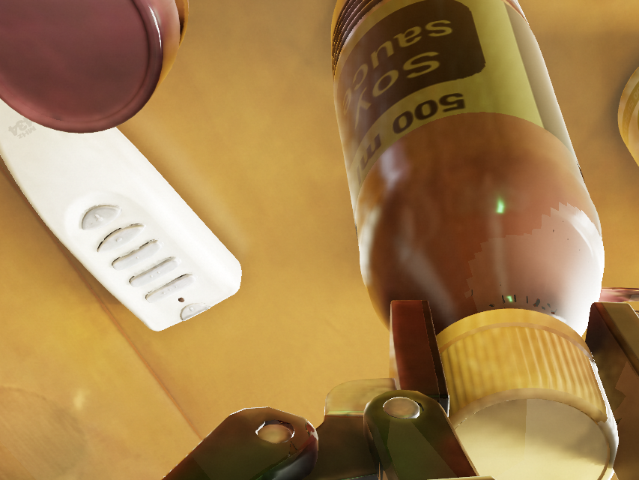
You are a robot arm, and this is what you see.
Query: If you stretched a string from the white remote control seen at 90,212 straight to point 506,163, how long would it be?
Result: I'd say 215 mm.
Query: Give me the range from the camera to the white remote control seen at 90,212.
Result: It's 350 mm away.
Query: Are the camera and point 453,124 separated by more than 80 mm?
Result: yes
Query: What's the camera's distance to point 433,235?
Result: Close to 174 mm.
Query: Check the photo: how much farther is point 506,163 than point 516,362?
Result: Roughly 35 mm farther from the camera.
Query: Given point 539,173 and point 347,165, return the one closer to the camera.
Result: Point 539,173, by the look of it.
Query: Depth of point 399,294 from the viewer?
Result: It's 179 mm away.
